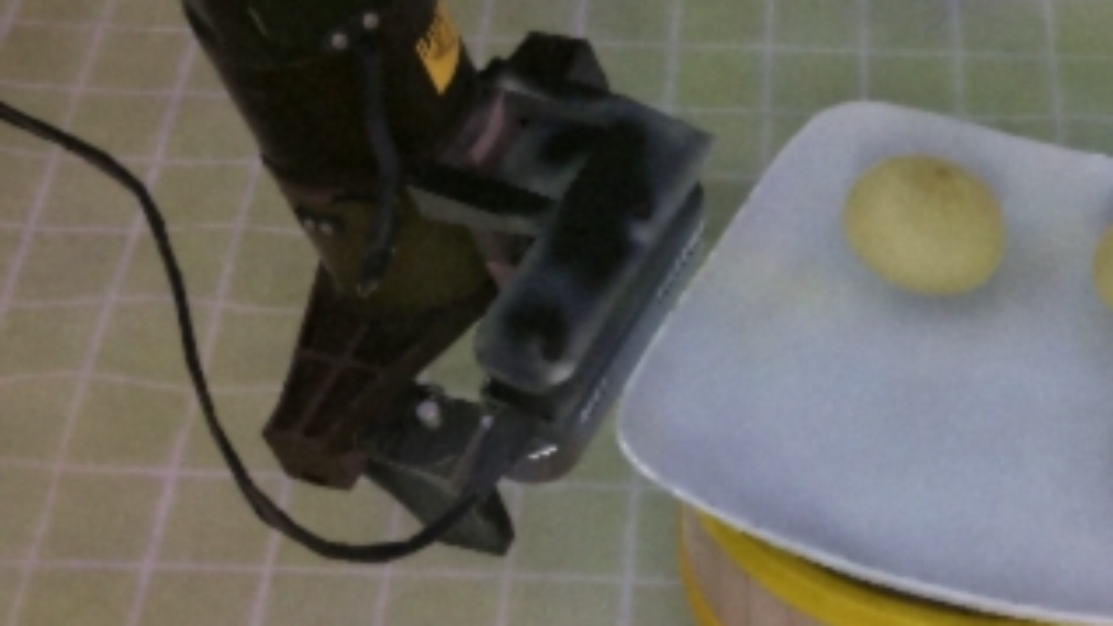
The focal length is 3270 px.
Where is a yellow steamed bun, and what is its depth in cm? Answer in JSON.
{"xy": [901, 239], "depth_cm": 107.5}
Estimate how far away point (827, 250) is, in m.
1.114
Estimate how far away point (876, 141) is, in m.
1.147
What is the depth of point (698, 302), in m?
1.071
